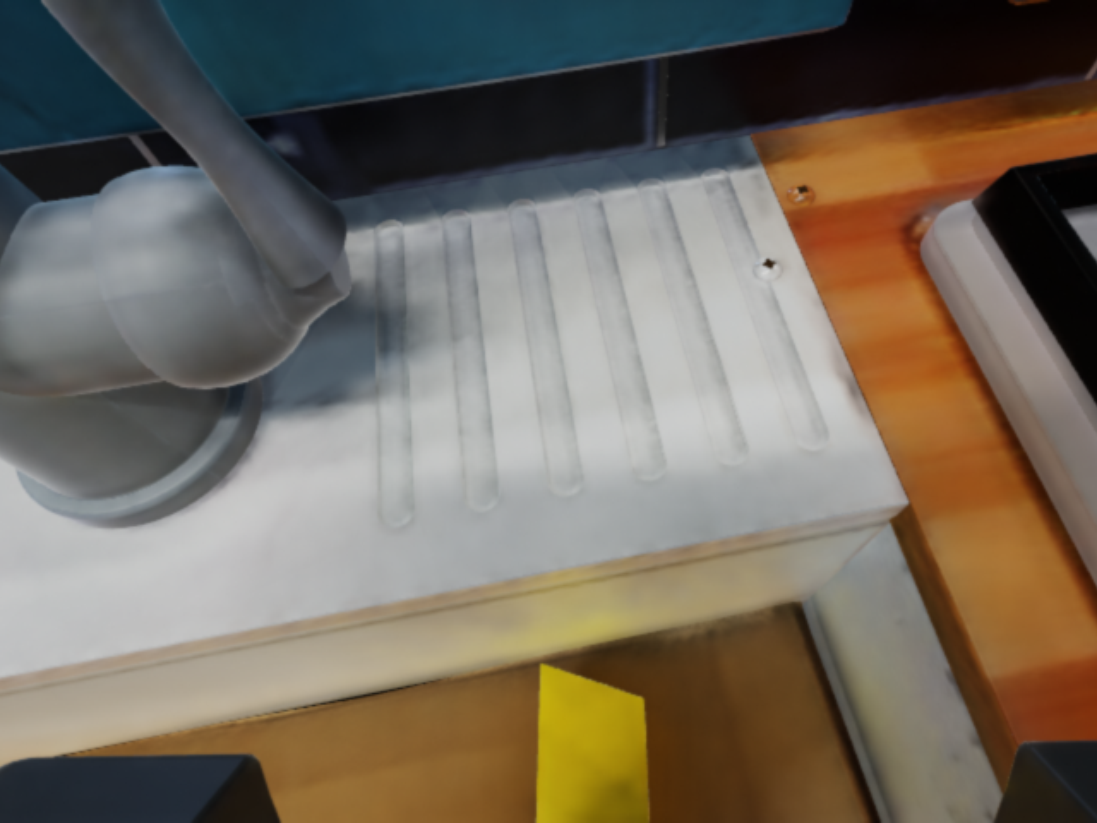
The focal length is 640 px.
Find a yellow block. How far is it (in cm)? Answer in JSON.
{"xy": [592, 720], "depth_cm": 16.3}
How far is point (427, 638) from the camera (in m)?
0.16
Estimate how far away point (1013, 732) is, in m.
0.11
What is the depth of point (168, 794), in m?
0.04
